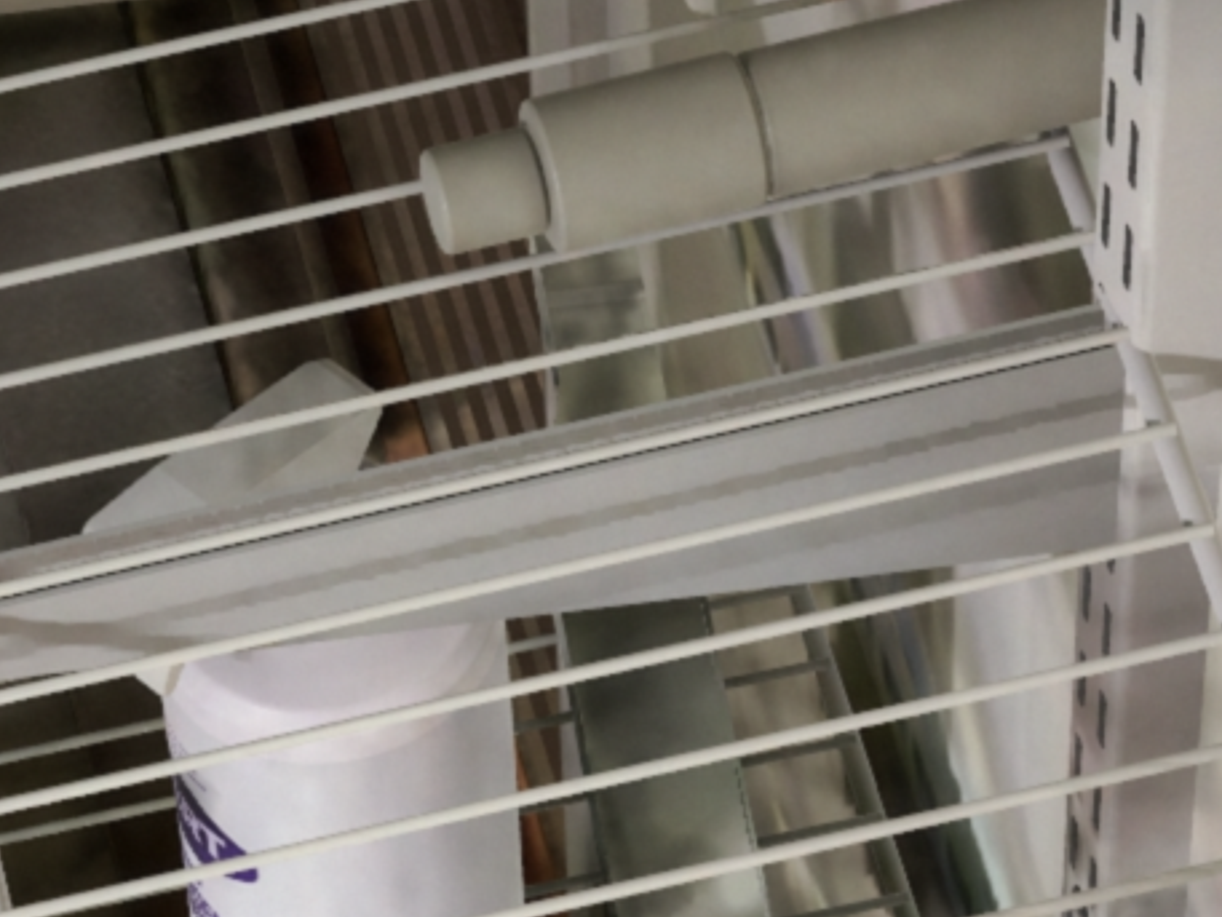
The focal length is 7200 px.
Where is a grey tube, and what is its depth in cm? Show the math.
Pixel: (889, 105)
Endpoints: (758, 48), (793, 192)
Apparent span = sqrt((793 - 758)^2 + (192 - 48)^2) = 148 px
Physical span: about 2.9 cm
Depth = focal length * physical span / apparent span = 7200 * 2.9 / 148 = 141.1 cm
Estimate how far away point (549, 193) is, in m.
1.430
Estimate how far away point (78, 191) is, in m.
3.314
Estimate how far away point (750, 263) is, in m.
1.996
